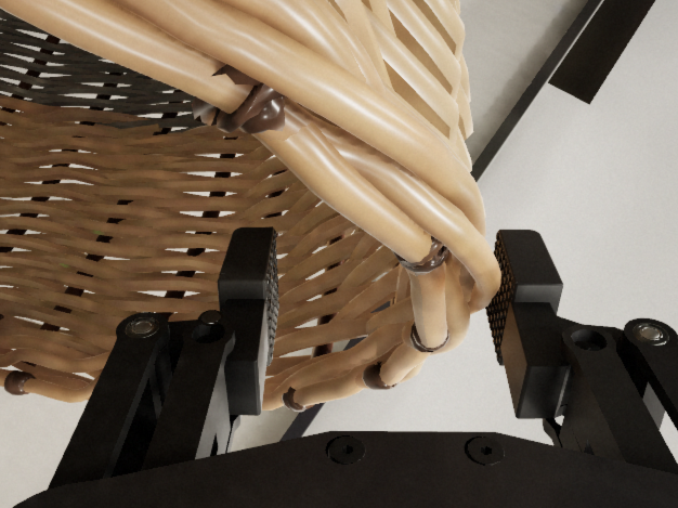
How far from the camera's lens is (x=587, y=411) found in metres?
0.102

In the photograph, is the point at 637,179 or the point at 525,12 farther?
the point at 525,12

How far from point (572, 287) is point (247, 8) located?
0.582 metres

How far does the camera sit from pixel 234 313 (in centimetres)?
11.7

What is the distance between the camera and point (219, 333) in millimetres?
111

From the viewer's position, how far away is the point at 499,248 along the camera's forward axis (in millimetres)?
131

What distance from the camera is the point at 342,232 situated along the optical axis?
0.704 feet

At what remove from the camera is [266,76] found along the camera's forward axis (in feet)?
0.225

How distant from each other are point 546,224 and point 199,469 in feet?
1.931

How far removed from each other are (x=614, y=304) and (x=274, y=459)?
0.571 meters

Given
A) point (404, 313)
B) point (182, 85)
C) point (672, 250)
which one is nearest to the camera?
point (182, 85)

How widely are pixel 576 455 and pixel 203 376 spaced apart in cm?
4.9

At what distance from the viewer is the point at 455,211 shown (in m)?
0.097

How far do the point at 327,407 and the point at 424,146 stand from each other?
1.574 feet

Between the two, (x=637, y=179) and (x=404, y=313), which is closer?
(x=404, y=313)

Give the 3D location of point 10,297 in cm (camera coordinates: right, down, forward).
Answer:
(-12.5, 1.7, 28.0)

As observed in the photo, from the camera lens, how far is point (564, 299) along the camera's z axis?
0.603 m

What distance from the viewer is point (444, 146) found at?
3.50 inches

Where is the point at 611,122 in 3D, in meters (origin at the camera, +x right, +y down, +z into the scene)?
(0.257, -0.124, 0.694)

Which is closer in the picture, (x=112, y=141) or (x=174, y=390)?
(x=174, y=390)

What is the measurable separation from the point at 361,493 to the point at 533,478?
0.019 m

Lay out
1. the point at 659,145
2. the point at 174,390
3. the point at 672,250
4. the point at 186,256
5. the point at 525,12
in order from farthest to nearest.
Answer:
the point at 525,12, the point at 659,145, the point at 672,250, the point at 186,256, the point at 174,390

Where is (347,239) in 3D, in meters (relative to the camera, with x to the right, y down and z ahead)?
(0.002, -0.004, 0.206)
